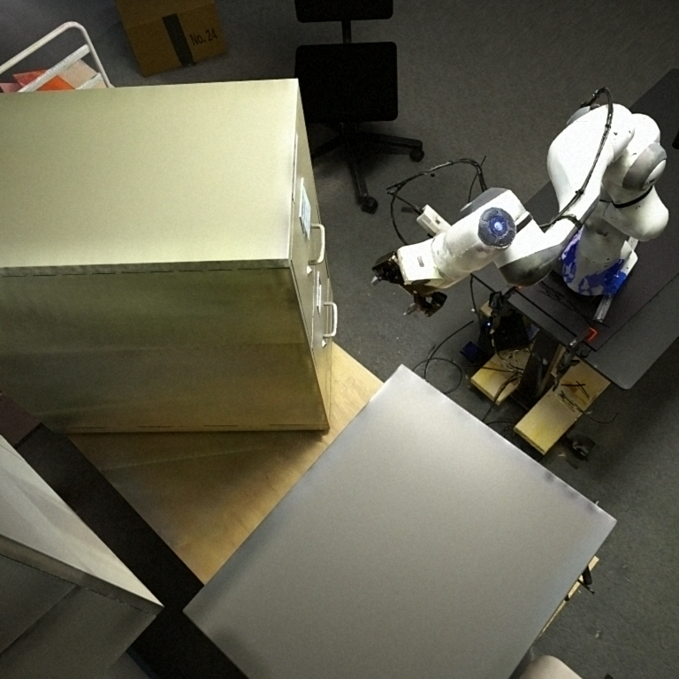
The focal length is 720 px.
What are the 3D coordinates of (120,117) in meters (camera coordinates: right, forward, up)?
(-0.385, 1.268, 0.391)

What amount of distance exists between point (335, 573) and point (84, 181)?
0.754 meters

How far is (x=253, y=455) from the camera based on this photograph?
178.0cm

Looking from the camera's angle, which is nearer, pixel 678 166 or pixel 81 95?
pixel 81 95

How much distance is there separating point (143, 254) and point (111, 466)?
84.2 centimetres

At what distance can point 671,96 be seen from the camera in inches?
95.20

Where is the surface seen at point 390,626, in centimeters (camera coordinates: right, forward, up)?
(6.6, 94.3, -37.5)

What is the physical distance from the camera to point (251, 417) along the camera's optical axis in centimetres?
172.7

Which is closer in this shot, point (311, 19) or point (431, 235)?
point (431, 235)

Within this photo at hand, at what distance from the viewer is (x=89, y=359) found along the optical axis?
4.732 feet

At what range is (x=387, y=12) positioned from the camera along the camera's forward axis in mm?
2938

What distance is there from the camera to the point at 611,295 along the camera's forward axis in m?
2.054

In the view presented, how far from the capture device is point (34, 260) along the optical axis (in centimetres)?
114.1

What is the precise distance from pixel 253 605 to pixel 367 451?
10.34 inches

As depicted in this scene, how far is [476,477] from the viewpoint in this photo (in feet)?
3.358

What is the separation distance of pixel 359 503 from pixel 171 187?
1.947ft
